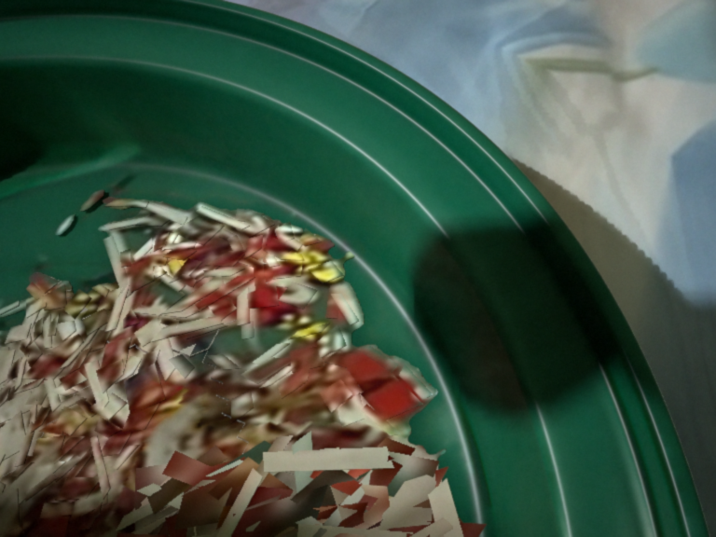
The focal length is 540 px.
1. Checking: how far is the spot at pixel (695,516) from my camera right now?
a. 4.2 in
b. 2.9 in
a
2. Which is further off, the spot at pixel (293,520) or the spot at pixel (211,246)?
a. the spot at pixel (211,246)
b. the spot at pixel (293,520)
a
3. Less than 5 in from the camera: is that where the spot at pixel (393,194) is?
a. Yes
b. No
b
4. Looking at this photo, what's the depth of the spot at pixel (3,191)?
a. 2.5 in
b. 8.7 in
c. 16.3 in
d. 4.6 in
b
